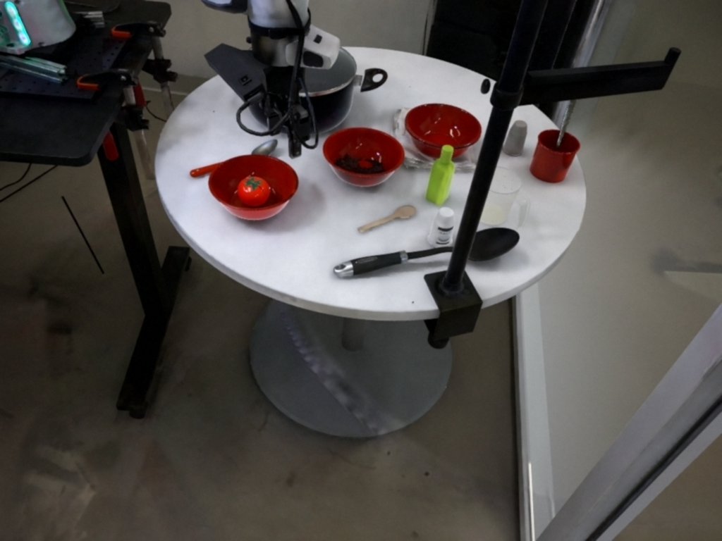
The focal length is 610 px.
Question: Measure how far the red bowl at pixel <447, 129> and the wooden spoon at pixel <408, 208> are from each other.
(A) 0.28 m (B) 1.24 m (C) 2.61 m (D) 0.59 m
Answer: (A) 0.28 m

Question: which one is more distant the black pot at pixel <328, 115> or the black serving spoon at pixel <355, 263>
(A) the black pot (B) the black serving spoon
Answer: (A) the black pot

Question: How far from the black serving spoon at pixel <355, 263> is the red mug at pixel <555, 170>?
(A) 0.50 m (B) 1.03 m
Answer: (A) 0.50 m

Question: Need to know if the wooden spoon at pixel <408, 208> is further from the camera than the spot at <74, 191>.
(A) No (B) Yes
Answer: (A) No

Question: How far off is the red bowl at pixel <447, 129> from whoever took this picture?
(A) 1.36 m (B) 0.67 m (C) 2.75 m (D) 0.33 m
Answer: (A) 1.36 m

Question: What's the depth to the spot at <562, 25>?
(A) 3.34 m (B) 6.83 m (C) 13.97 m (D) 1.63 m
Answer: (D) 1.63 m

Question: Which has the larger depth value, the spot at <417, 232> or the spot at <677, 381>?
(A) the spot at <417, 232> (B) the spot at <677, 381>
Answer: (A) the spot at <417, 232>

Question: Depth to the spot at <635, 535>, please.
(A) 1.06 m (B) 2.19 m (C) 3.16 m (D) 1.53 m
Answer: (D) 1.53 m

